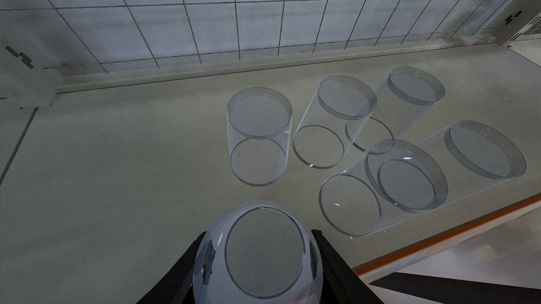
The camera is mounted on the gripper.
lateral offset of the drinking glass seen at column 249, row 108 from the gripper fingers?
Answer: left by 0.4 inches
Would you say the end effector should go up or down, in its camera view, to point directly at the drinking glass seen at column 249, row 108?
Answer: up
how do i move the hand so it points straight at the clear drinking glass seen at column 382, row 196, left/right and up/down
Answer: right by 3.0 inches, up by 0.4 inches
How far is it, along the gripper's heading, from the fingertips to the drinking glass seen at column 249, row 108?
Answer: 3.3 inches
